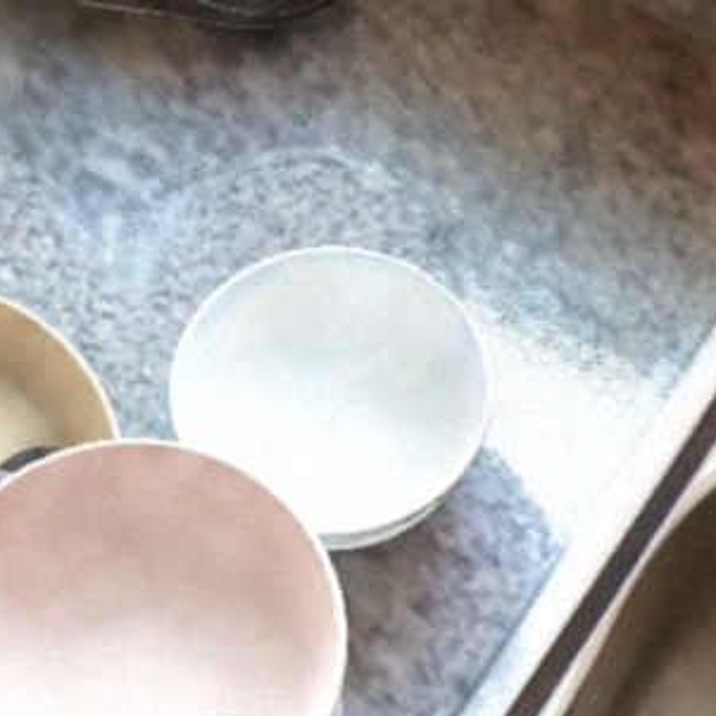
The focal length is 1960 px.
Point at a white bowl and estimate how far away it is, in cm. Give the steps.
Pixel: (341, 407)
Edges: (214, 292), (463, 475)
Span in the image = sqrt((463 - 214)**2 + (475 - 292)**2) = 309 px
Physical span ~ 11.6 cm
Distance = focal length * physical span / span in the image = 1960 * 11.6 / 309 = 73.6 cm
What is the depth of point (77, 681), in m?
0.569
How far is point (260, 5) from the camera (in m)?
0.821
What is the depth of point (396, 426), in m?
0.770
